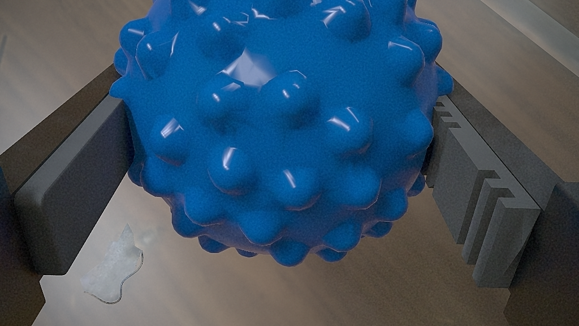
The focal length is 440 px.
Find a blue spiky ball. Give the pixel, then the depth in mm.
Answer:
[281,89], 56 mm

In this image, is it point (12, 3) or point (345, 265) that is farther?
point (12, 3)

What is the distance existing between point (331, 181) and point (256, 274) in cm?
11.5

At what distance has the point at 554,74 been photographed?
0.204 metres

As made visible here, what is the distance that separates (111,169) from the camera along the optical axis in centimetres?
6.6

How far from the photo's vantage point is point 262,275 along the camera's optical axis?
16.9 centimetres

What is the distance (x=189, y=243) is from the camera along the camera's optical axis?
0.172m

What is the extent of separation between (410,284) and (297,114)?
0.436 ft

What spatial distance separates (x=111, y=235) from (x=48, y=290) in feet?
0.094

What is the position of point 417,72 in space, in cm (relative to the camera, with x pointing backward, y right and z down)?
(-6.3, 1.8, -1.3)

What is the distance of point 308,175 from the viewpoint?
6.1cm

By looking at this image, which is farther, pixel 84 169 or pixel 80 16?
pixel 80 16

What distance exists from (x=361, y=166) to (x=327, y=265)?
4.52 inches

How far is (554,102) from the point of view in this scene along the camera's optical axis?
0.199 metres

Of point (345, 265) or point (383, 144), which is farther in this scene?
point (345, 265)

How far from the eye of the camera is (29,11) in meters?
0.207

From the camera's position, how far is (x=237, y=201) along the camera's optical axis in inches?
2.54

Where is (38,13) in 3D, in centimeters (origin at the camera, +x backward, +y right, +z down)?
(-20.6, -11.6, -6.9)
